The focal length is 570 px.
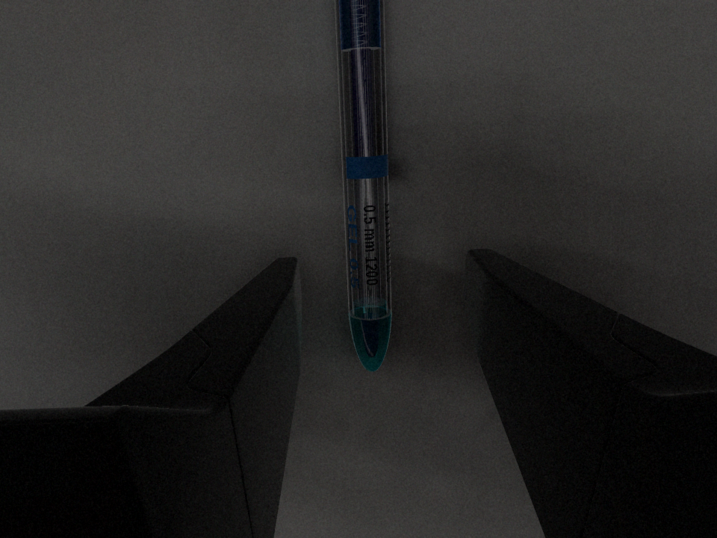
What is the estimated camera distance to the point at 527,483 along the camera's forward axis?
0.291 feet

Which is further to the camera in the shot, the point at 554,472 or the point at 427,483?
the point at 427,483

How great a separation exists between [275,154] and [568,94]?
0.067 metres

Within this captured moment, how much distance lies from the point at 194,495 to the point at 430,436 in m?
0.107

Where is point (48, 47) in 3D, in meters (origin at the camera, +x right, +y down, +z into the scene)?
(-0.069, -0.049, 0.121)

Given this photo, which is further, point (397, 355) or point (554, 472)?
point (397, 355)

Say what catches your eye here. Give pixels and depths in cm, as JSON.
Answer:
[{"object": "pen", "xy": [360, 124], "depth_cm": 11.8}]

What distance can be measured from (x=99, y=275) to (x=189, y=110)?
46mm

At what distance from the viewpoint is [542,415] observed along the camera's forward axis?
0.081 metres

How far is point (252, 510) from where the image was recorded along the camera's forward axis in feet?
0.235

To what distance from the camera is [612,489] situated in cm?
6.6

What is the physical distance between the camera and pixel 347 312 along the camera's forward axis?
140 millimetres

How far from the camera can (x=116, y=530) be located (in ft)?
0.136

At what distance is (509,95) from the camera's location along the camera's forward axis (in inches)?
5.05

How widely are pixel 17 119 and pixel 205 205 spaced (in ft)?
0.153

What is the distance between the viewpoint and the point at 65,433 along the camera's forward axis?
36 millimetres

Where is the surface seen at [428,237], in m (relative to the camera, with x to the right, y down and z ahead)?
(0.016, -0.008, 0.136)

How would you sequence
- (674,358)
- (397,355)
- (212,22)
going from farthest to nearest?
1. (397,355)
2. (212,22)
3. (674,358)
